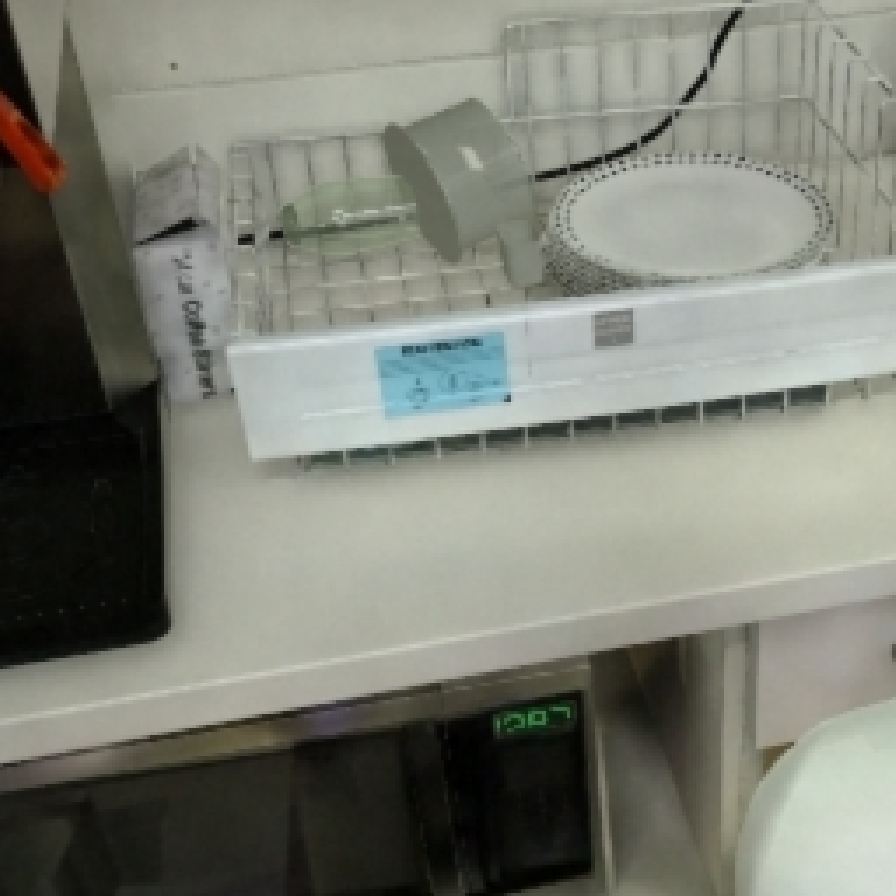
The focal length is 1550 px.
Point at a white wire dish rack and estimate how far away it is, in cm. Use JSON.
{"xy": [607, 341], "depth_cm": 115.1}
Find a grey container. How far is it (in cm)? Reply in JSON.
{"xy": [516, 271], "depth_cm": 139.1}
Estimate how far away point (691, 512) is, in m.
1.158
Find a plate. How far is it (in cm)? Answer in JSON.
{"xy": [736, 215], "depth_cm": 144.3}
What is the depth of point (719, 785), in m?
1.300
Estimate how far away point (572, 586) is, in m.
1.094
